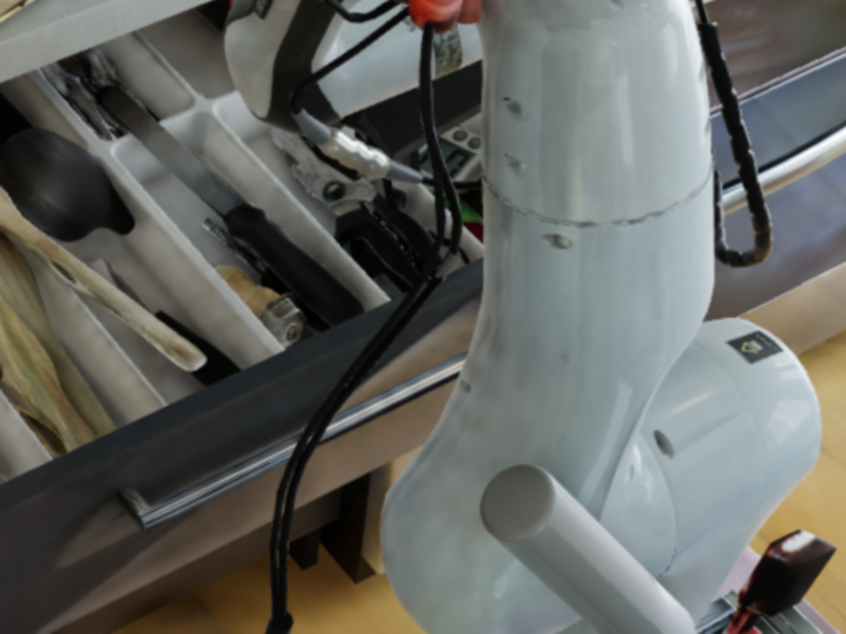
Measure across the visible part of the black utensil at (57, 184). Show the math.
Actual size: about 9.9 cm
Edges: (10, 138), (100, 227)
Size in pixels = sqrt((100 - 10)^2 + (227 - 138)^2) = 127 px
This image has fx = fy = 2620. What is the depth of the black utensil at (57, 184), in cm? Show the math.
Depth = focal length * actual size / size in pixels = 2620 * 9.9 / 127 = 204.2 cm
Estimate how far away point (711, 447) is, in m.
1.31
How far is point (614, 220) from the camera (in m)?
1.20
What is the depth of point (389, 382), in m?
1.82
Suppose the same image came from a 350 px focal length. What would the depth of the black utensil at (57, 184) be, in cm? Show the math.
Depth = focal length * actual size / size in pixels = 350 * 9.9 / 127 = 27.3 cm
